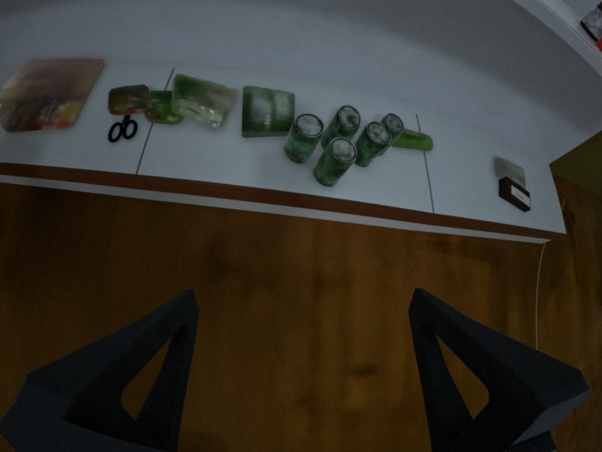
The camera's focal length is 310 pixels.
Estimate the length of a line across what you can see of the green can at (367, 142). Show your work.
Actual size ≈ 6.1 cm
Edges: (359, 135), (380, 154)
Size in pixels = sqrt((380 - 359)^2 + (154 - 135)^2) = 28 px
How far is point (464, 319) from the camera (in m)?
0.083
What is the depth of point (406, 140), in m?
0.757
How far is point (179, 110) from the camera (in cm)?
59.5
